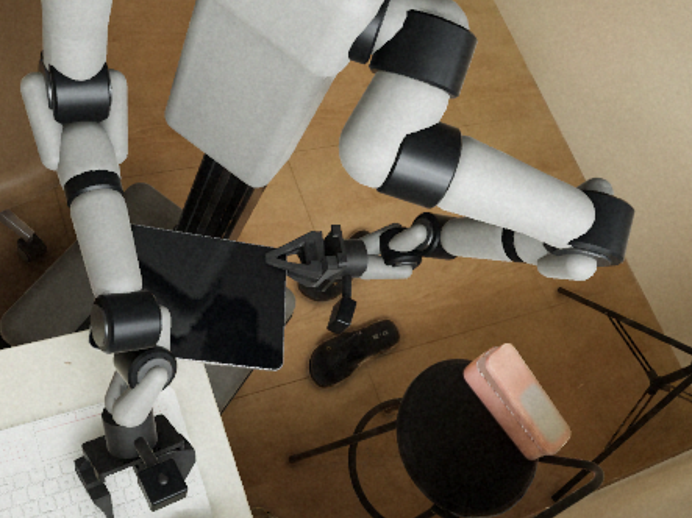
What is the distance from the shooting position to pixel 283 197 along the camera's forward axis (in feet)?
7.088

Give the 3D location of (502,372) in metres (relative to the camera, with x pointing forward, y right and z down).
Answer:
(1.467, 0.284, 0.206)

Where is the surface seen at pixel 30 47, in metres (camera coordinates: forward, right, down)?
(1.528, -0.607, -0.408)

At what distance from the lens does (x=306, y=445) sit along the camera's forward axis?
189.4 cm

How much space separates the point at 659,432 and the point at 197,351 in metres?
1.688

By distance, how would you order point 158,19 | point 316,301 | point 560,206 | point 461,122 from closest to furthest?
1. point 560,206
2. point 316,301
3. point 158,19
4. point 461,122

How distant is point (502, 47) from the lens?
8.913 ft

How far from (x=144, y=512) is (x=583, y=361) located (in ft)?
5.272

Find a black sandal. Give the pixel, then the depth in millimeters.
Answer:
[360,344], 2038 millimeters

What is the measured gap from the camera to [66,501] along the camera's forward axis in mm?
939

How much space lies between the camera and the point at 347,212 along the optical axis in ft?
7.261

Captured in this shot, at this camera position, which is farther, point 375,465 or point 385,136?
point 375,465

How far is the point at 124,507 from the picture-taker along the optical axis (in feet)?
3.149

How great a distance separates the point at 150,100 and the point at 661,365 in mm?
1645

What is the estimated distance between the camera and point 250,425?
1866 millimetres

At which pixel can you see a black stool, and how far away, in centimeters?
[489,462], 147.5 centimeters

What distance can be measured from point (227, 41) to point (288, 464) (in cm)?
121.1

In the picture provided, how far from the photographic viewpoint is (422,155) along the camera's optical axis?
78.2 cm

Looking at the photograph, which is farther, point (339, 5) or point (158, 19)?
point (158, 19)

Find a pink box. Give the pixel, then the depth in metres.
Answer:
(531, 422), 1.456 metres
